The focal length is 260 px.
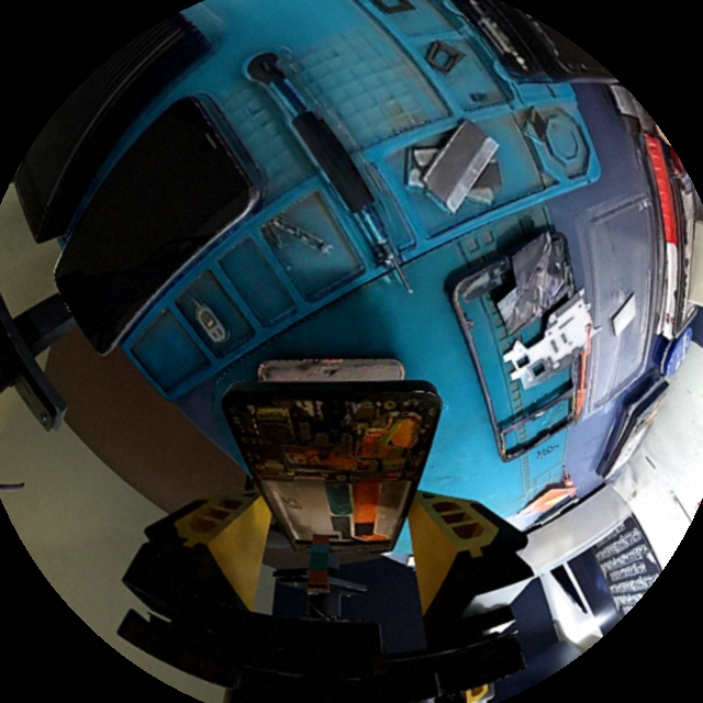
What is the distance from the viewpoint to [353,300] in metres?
0.110

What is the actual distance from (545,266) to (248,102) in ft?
0.485

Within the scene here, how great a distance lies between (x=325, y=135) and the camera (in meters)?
0.069

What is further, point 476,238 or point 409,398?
point 476,238

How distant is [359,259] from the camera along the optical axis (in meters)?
0.100

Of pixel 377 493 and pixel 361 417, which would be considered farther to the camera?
pixel 377 493

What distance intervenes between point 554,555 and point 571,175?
494mm

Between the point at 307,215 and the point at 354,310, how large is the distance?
0.147ft

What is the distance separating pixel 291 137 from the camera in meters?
0.076

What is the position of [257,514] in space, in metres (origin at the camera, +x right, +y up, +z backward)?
(-0.043, -0.074, -0.098)

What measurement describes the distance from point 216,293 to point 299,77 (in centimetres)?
10.2

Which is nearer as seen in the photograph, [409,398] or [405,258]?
[409,398]

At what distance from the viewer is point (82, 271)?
8.3 centimetres

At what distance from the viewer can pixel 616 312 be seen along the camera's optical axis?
0.111 m

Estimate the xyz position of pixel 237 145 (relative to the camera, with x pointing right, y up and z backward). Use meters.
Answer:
(-0.046, 0.082, -0.075)

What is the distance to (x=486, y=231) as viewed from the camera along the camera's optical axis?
9.5 centimetres

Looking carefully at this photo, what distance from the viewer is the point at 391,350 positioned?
12.3 centimetres

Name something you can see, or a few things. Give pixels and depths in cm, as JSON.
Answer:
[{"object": "dark grey foil sheet", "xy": [521, 307], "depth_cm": 10.7}, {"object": "black smartphone", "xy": [155, 215], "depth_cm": 7.8}, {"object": "grey rectangular plate", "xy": [464, 169], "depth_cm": 7.8}, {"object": "precision screwdriver", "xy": [364, 207], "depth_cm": 8.2}]
